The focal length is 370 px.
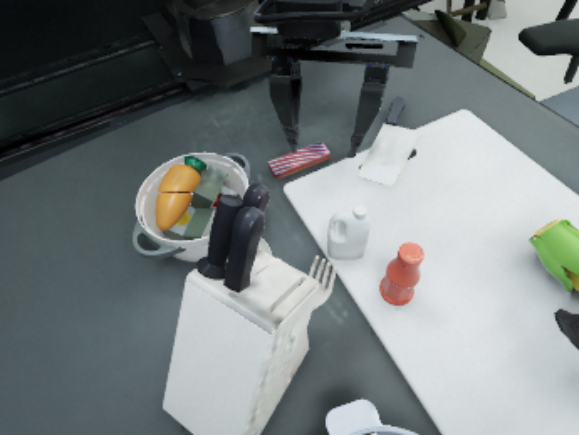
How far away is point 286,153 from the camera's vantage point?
0.484m

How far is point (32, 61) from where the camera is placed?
24.67 inches

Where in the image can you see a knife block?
(205, 377)

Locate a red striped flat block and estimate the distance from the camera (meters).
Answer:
(311, 158), 0.459 meters

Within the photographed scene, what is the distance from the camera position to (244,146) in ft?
1.626

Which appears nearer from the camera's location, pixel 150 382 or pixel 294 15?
pixel 294 15

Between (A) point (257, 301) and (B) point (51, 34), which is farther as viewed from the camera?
(B) point (51, 34)

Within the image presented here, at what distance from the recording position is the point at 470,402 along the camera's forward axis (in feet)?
1.005

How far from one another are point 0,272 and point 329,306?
1.186 ft

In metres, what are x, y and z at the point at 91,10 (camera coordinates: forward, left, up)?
(0.627, 0.349, 0.363)

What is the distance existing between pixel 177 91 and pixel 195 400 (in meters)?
0.455

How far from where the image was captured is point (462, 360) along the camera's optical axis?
1.065 feet

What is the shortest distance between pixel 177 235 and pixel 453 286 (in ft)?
0.930

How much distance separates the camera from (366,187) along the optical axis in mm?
437

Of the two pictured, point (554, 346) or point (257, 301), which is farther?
point (554, 346)

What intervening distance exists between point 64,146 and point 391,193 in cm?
45.4

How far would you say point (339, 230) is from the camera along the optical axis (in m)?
0.359

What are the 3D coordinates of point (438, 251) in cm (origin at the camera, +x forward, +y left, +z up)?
(38.5, -15.1, -3.3)

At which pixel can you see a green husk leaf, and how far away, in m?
(576,256), 0.329 m

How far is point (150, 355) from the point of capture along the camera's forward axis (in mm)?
345

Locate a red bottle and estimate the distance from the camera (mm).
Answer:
[412, 256], 299 mm
